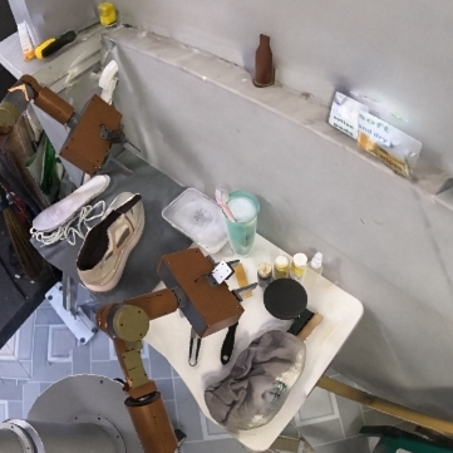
* **the black round disc at (276, 299) span across:** 3.8 in
* **camera proximity the black round disc at (276, 299) vs the crumpled grey cloth at (259, 373):** The crumpled grey cloth
